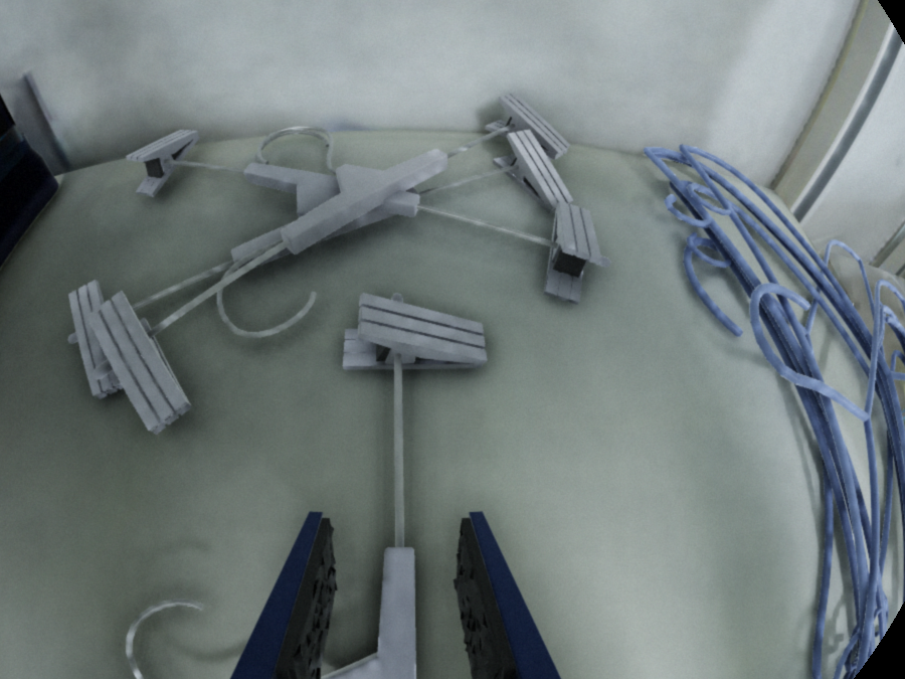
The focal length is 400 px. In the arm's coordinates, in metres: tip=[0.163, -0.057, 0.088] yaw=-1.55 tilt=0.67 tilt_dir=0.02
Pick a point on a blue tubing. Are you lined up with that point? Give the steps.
Blue tubing: pixel (811, 412)
Spot straight below the gripper: (396, 554)
Offset right in the image ~ 0.224 m
Offset up in the image ~ 0.028 m
Image right, in the arm's axes = (cos(yaw), sin(yaw)) = (cos(-1.55), sin(-1.55)) = (0.021, -1.000)
Image up, in the arm's axes = (-sin(yaw), cos(yaw)) = (1.000, 0.021)
Move = offset right * image right + offset up * image up = 0.224 * (0.021, -1.000) + 0.028 * (1.000, 0.021) = (0.033, -0.223) m
Goal = tip + move = (0.163, -0.057) + (0.033, -0.223) = (0.196, -0.280) m
Length of the move = sqrt(0.033**2 + (-0.223)**2) = 0.225 m
Lined up (within 0.02 m)? 0.225 >= 0.02, so no
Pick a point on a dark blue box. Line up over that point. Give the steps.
Dark blue box: pixel (17, 181)
Spot straight below the gripper: (396, 554)
Offset right in the image ~ -0.299 m
Offset up in the image ~ 0.204 m
Image right, in the arm's axes = (cos(yaw), sin(yaw)) = (cos(-1.55), sin(-1.55)) = (0.021, -1.000)
Image up, in the arm's axes = (-sin(yaw), cos(yaw)) = (1.000, 0.021)
Move = offset right * image right + offset up * image up = -0.299 * (0.021, -1.000) + 0.204 * (1.000, 0.021) = (0.198, 0.303) m
Goal = tip + move = (0.163, -0.057) + (0.198, 0.303) = (0.361, 0.246) m
Length of the move = sqrt(0.198**2 + 0.303**2) = 0.362 m
Lined up to begin with (within 0.02 m)? 0.362 >= 0.02, so no
